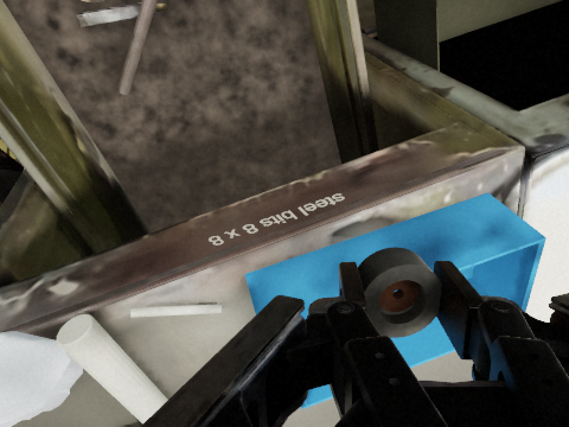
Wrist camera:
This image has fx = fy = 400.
- Give me the direct distance from the long pinkish-grey rod @ (136, 42) to the spot at pixel (411, 356). Give it in mm. Answer in a sentence.
- My estimate is 462 millimeters.
- How far away does the long pinkish-grey rod @ (136, 42) sit from the point where this was shot, in mm? Tell me briefly.
- About 495 millimeters.
- What depth would a depth sensor at the camera report for the spot at pixel (332, 101), in mm? Tell me briefly.
- Estimated at 591 millimeters.
- Distance of the spot at pixel (36, 0) from the lens, in mm? Tell me briefly.
- About 477 millimeters from the camera.
